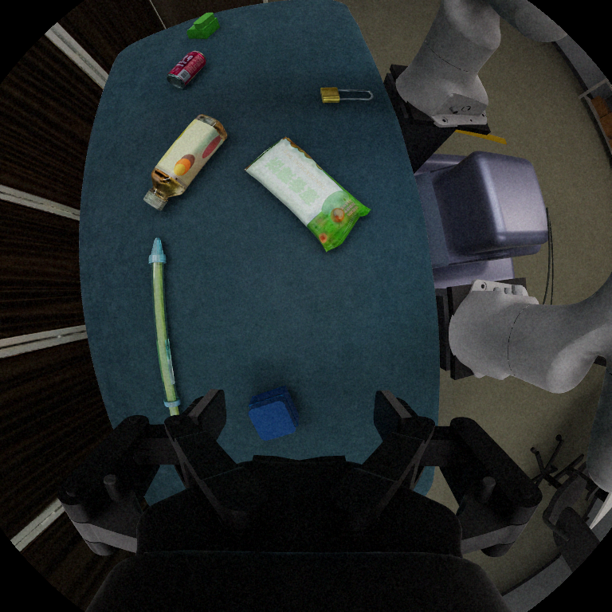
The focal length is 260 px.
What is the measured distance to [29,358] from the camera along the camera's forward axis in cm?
47.2

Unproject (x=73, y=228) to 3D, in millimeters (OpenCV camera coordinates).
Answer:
(-1050, -351, 808)

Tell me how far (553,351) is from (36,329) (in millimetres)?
1222

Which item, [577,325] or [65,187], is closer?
[577,325]

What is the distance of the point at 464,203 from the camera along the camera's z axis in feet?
1.512

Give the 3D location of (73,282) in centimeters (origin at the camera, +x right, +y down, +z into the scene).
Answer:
(-96.2, -9.7, 77.3)

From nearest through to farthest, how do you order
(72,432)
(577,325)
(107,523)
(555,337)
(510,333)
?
1. (107,523)
2. (577,325)
3. (555,337)
4. (510,333)
5. (72,432)

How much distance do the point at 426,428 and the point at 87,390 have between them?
1102 millimetres

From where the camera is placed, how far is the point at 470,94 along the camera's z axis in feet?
0.988

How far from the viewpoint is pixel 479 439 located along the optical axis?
0.240 feet

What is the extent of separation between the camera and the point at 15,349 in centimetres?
42.1

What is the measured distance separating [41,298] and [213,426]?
1012 mm

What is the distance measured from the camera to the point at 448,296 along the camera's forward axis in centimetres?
41.5

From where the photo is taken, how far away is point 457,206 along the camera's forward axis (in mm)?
494

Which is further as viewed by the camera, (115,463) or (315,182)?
(315,182)

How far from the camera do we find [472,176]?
15.96 inches

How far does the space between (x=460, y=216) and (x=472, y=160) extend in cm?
13.4
